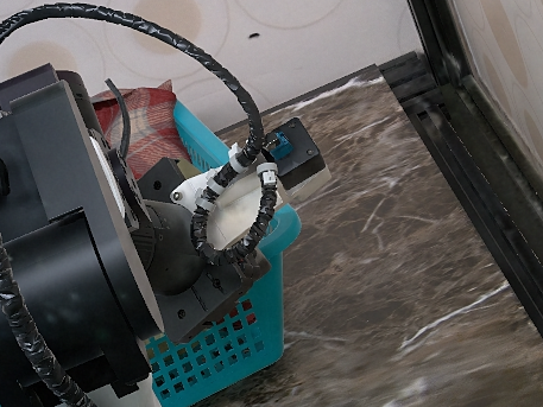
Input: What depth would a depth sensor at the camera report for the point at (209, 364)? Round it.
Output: 1.5 metres
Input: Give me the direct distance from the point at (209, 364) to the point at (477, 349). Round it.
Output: 0.2 metres
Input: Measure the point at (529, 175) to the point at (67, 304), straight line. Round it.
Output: 0.8 metres
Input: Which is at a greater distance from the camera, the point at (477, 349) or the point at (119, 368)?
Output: The point at (477, 349)
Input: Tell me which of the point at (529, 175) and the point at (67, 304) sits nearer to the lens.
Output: The point at (67, 304)
